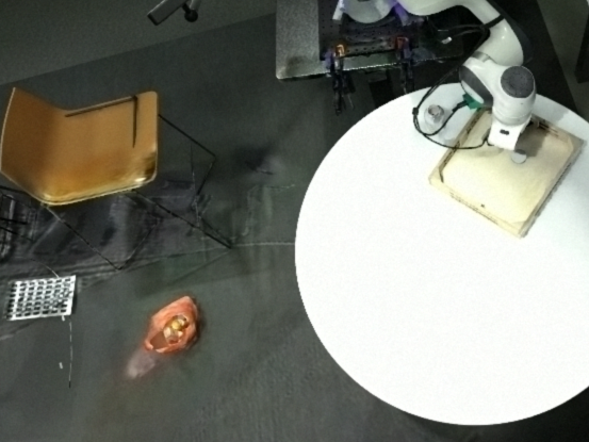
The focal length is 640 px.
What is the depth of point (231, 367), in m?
2.681
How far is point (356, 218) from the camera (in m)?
1.715
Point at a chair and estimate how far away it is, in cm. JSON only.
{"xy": [109, 138], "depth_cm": 238.3}
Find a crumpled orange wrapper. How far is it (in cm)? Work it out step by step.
Pixel: (185, 306)
Edges: (167, 353), (177, 300)
Apparent size = √((177 − 167)² + (353 − 300)²) = 54 px
True size ≈ 23.1 cm
Depth = focal length × true size / apparent size = 640 × 23.1 / 54 = 273.8 cm
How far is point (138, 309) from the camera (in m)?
2.853
